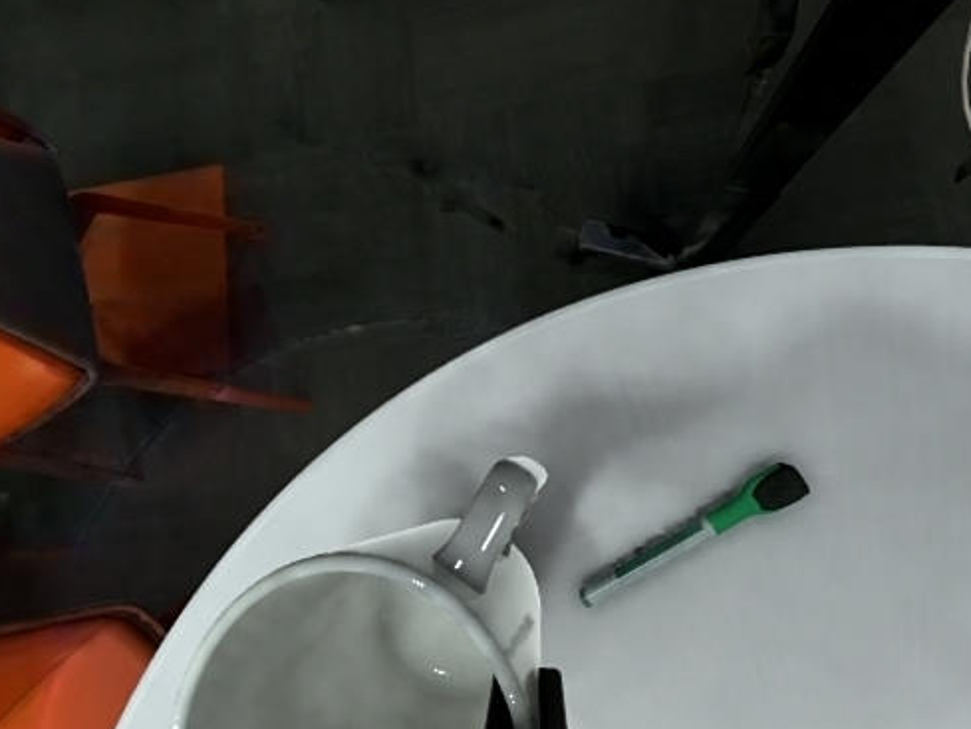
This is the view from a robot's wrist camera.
1. What's the forward offset of the green marker near (x=638, y=563) from the fingertips along the tool axis in centimeters? Number only.
8.1
2. Relative to my fingertips, how far to the side is the green marker near (x=638, y=563) in centimeters?
right by 5.4
3. How much should the hand move up or down, in its own frame, to line up with the green marker near (x=638, y=563) in centimeters?
up by 1.1
